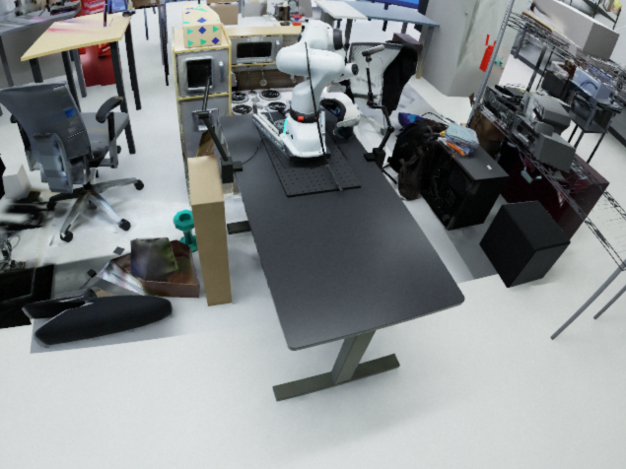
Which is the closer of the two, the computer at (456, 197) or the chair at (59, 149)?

chair

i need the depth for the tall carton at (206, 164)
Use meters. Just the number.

1.54

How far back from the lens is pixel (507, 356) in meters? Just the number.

1.84

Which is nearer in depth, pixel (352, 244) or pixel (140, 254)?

pixel (352, 244)

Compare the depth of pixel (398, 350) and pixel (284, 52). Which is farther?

pixel (398, 350)

